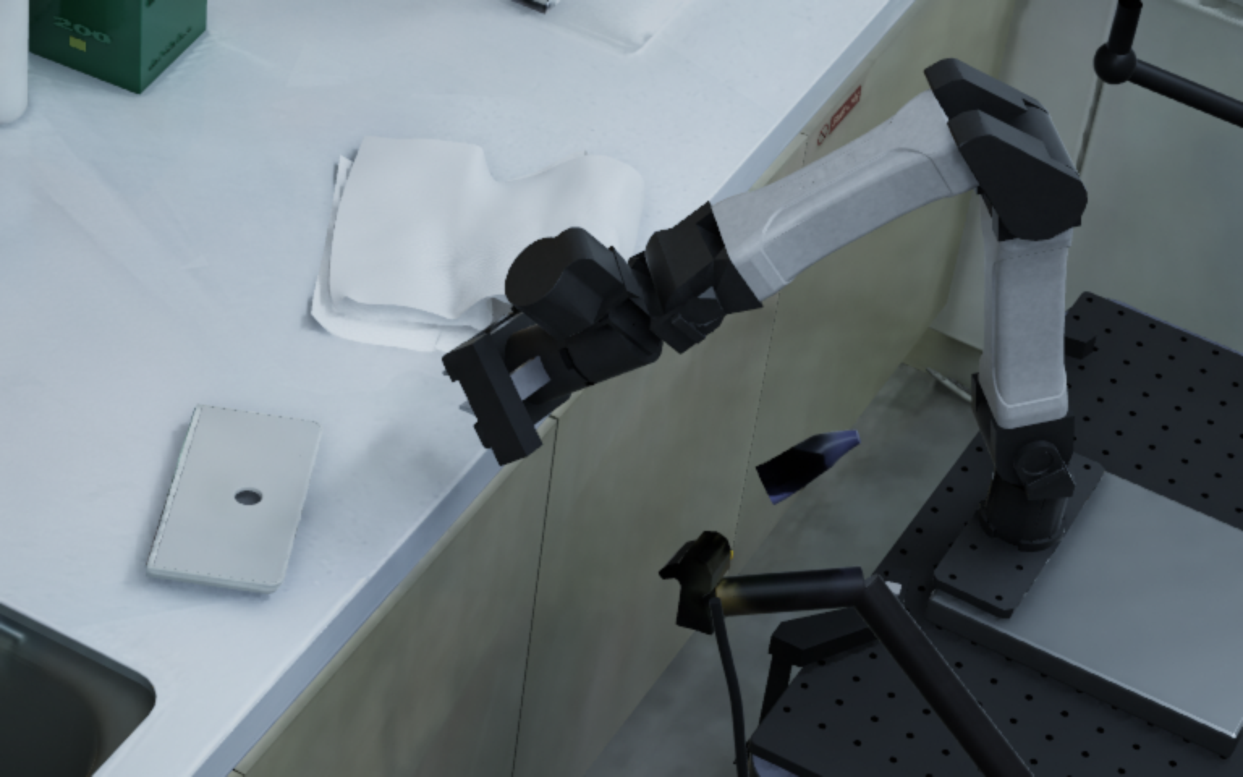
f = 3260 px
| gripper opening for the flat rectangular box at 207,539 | 10 cm. |
